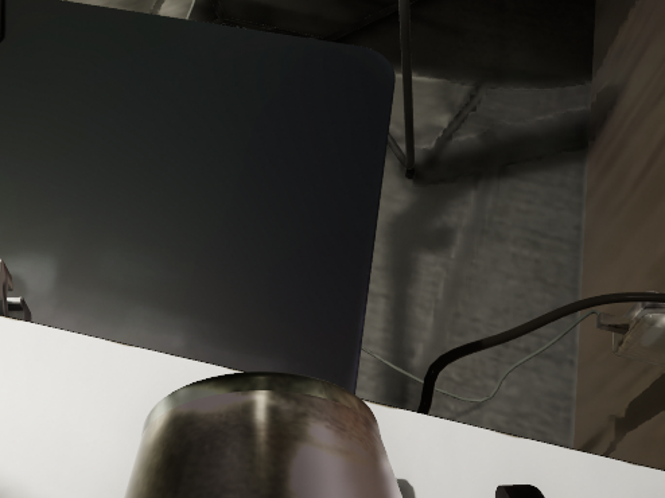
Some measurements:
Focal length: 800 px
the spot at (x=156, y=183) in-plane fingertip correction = 3.0 centimetres left, 2.9 centimetres up.
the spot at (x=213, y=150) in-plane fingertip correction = 0.9 centimetres left, 4.0 centimetres up.
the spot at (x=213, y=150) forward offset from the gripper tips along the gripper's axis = 16.2 centimetres.
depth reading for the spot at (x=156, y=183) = 29.6 centimetres.
